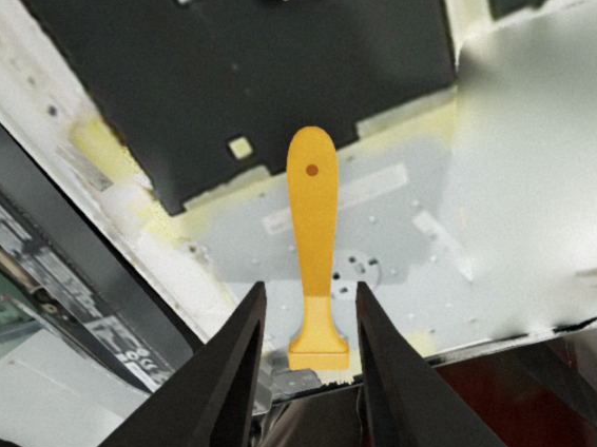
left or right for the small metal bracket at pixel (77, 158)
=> left
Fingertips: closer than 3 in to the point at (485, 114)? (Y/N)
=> N
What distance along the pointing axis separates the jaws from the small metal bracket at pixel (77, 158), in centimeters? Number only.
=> 1.3
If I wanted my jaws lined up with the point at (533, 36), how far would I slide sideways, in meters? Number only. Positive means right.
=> 0.071
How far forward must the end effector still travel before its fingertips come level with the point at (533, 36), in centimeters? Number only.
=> 2.0
